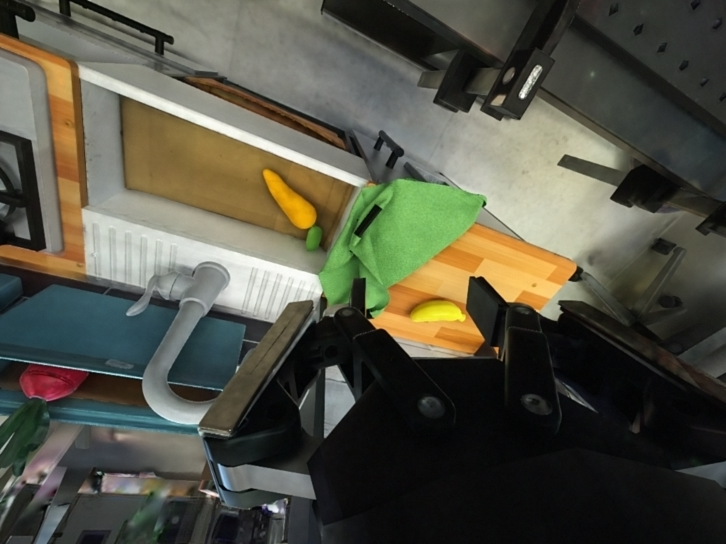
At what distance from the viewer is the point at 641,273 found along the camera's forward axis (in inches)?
51.88

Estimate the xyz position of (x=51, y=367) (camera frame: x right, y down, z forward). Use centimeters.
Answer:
(-32.5, 10.0, 30.8)

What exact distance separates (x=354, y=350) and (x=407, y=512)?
0.06 m

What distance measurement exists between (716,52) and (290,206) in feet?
1.45

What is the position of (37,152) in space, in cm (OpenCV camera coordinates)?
(-35.0, -12.8, 31.7)

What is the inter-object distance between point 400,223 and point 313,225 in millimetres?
158

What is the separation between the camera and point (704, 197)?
0.29m

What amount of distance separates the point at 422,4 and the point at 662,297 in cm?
186.8

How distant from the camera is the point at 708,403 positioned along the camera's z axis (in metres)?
0.07

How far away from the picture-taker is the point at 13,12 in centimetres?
31.0

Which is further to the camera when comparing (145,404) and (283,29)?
(283,29)

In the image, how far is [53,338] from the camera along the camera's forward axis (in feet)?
1.02

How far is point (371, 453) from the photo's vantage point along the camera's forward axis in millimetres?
68

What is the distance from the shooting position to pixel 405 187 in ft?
1.28

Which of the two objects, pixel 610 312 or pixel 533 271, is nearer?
pixel 533 271

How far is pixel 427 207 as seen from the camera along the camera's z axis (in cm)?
40.8
